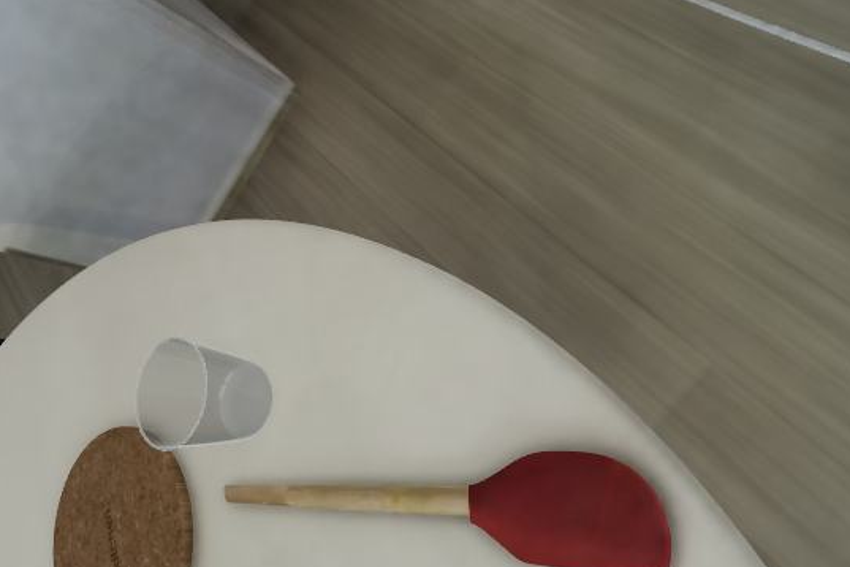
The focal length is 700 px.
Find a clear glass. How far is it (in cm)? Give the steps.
Pixel: (217, 410)
Opposite edges: (138, 382), (264, 424)
Span in pixels = √((264 − 138)² + (424 − 382)²) = 133 px
True span ≈ 9.3 cm
Distance = focal length × true span / span in pixels = 700 × 9.3 / 133 = 48.9 cm
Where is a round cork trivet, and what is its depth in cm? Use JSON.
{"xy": [106, 499], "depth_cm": 59.6}
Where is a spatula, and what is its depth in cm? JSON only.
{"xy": [570, 515], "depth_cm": 36.1}
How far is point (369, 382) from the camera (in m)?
0.463
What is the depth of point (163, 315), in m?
0.603
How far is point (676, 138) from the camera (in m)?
1.148
